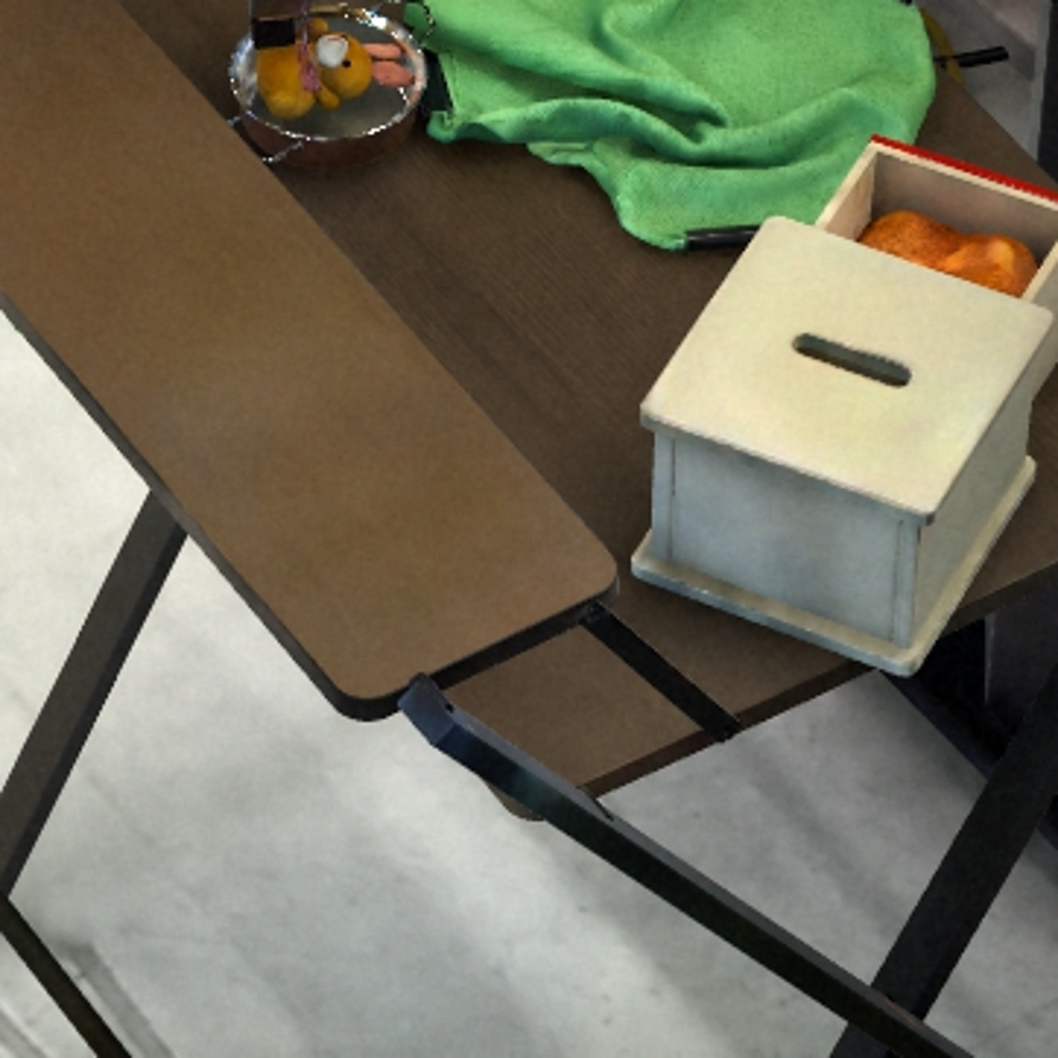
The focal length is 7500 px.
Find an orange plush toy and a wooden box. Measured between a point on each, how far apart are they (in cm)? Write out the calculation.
Orange plush toy: pixel (340, 56), depth ≈ 375.4 cm
Wooden box: pixel (901, 401), depth ≈ 348.5 cm
Gap across the image ≈ 30.3 cm
Depth gap = 375.4 - 348.5 = 26.9 cm
Straight-line distance = sqrt(gap across the image^2 + depth gap^2) = sqrt(30.3^2 + 26.9^2) = 40.5 cm
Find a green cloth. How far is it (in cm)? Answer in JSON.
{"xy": [735, 51], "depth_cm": 381.3}
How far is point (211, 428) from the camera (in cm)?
346.7
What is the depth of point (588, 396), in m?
3.65
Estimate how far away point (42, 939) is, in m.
4.35
